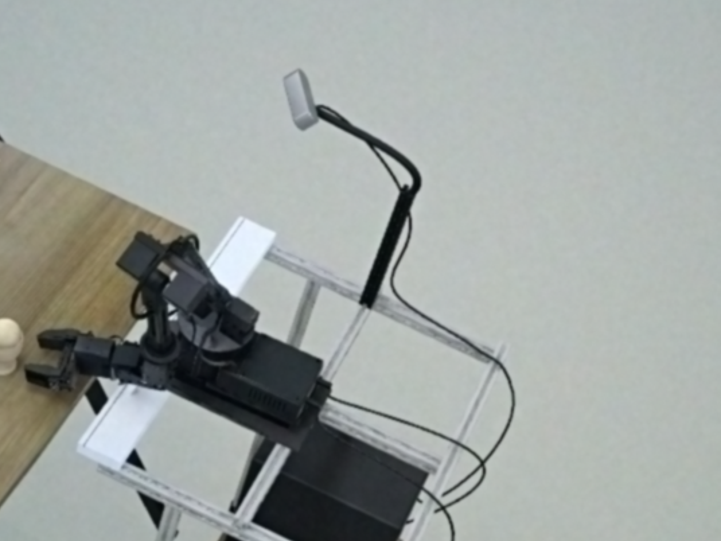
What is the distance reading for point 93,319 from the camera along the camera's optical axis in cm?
233.1

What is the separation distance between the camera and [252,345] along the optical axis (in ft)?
7.550

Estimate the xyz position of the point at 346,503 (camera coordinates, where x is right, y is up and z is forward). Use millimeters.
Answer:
(-21, -349, 2535)

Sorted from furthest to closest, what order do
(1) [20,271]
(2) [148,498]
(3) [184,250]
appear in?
(2) [148,498] > (1) [20,271] > (3) [184,250]

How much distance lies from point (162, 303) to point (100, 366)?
22.6 centimetres

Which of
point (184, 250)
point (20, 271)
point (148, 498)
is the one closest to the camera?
point (184, 250)

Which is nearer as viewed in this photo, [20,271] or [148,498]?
[20,271]

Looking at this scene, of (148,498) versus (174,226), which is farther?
(148,498)

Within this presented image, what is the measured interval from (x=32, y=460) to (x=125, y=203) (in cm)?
48.3

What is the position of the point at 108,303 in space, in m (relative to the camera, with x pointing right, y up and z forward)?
(-0.346, -0.046, 2.357)

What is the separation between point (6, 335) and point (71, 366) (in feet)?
0.388

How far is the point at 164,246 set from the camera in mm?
1990

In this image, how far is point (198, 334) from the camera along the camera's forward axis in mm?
2243

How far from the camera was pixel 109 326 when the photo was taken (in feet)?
7.645

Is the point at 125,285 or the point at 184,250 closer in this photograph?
the point at 184,250

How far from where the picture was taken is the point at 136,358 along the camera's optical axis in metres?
2.185

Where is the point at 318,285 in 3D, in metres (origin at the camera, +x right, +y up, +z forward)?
(-0.063, -0.023, 2.558)

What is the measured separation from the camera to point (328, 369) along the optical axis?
2.400 metres

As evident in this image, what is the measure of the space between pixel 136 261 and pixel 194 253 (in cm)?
6.7

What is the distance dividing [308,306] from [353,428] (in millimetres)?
293

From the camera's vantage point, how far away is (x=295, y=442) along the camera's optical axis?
2.281 m

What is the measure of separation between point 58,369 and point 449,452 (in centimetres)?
54.4

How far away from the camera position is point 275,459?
2.268 m
